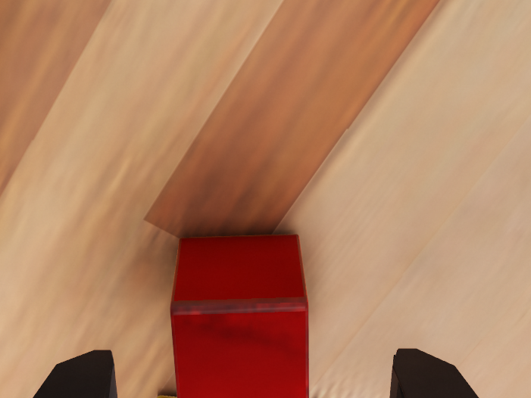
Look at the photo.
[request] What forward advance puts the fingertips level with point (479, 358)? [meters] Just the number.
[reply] 0.041
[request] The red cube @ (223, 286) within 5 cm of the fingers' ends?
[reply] yes
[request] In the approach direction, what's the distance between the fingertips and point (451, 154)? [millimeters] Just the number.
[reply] 42
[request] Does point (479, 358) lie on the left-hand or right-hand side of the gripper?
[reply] right
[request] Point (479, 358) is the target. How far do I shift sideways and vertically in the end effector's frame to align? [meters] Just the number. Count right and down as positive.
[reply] 0.057, 0.025
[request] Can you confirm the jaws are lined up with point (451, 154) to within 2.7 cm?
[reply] no
